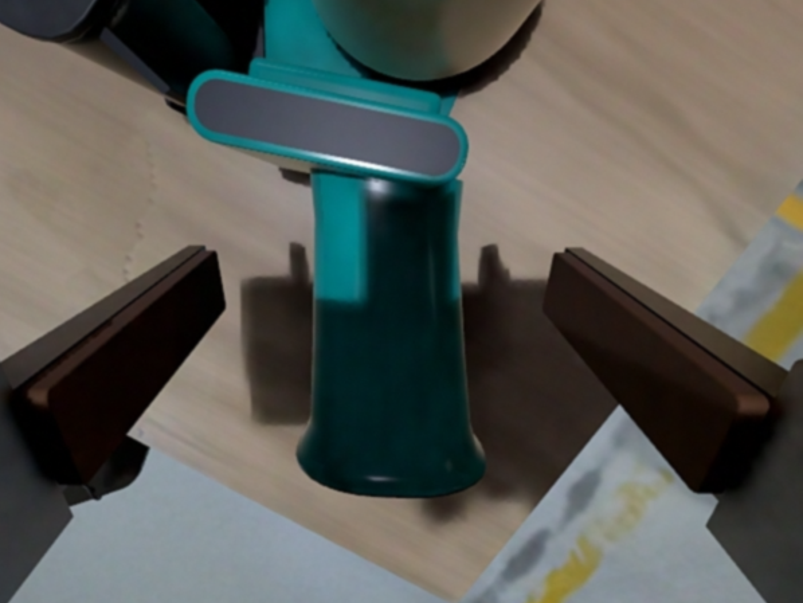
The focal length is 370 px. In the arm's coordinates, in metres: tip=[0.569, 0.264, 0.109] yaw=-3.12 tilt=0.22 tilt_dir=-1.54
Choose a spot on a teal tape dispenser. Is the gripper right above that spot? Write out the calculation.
Teal tape dispenser: at (298, 10)
Spot straight below the gripper: (383, 264)
Gap right in the image ≈ -0.032 m
Gap up in the image ≈ 0.091 m
Image right, in the arm's axes = (cos(yaw), sin(yaw)) = (cos(-3.12), sin(-3.12)) = (-1.000, -0.022)
Image up, in the arm's axes = (-sin(yaw), cos(yaw)) = (0.022, -1.000)
Move = gap right · image right + gap up · image up = -0.032 · (-1.000, -0.022) + 0.091 · (0.022, -1.000) = (0.034, -0.090) m
Target = tip + move = (0.569, 0.264) + (0.034, -0.090) = (0.603, 0.174) m
Length of the move = √(0.034² + (-0.090)²) = 0.096 m
Lined up (within 0.02 m)? 0.096 ≥ 0.02, so no
